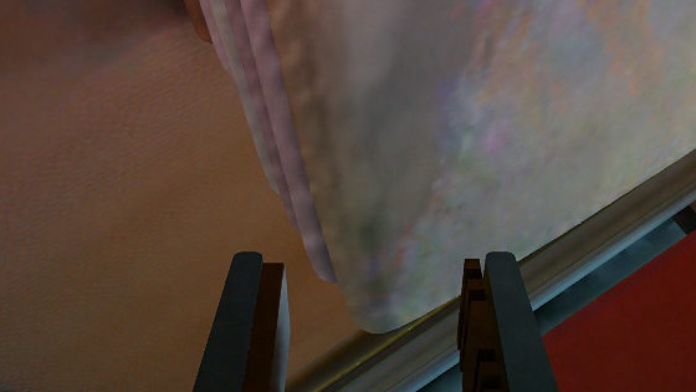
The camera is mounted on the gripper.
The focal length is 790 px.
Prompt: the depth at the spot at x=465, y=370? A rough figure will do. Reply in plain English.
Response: Around 11 cm.

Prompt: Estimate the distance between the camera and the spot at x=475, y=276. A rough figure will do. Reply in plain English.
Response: Its depth is about 11 cm.

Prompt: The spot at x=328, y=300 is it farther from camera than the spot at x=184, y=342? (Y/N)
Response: Y.

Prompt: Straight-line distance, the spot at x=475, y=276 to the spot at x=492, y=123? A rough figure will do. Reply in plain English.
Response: My estimate is 4 cm.

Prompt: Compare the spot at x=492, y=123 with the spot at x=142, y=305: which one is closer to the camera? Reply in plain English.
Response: The spot at x=492, y=123 is the nearer one.

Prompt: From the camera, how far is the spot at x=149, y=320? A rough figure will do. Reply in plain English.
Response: Roughly 39 cm from the viewpoint.

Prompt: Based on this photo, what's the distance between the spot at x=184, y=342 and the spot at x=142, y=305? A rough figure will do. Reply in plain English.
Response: It's about 8 cm.

